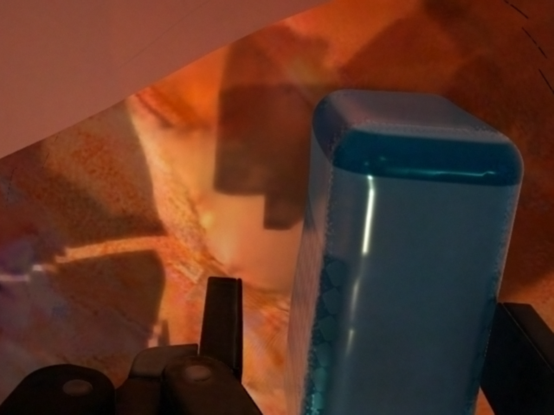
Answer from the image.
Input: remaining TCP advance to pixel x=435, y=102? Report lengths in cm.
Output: 2.2 cm along the approach axis.
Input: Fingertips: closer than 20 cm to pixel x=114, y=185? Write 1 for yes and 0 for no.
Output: 1
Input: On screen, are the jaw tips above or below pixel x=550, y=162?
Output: In the frame, the jaw tips are below pixel x=550, y=162.
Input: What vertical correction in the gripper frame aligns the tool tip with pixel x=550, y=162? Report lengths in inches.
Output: It's 1.0 in up.
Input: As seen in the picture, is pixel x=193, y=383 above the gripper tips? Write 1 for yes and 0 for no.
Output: 0.
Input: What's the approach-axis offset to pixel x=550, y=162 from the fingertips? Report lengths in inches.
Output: 1.7 in ahead.
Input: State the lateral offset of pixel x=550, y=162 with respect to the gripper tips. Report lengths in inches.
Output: Around 2.1 in to the right.
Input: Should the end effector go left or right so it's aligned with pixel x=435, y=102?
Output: It's right for pixel x=435, y=102.
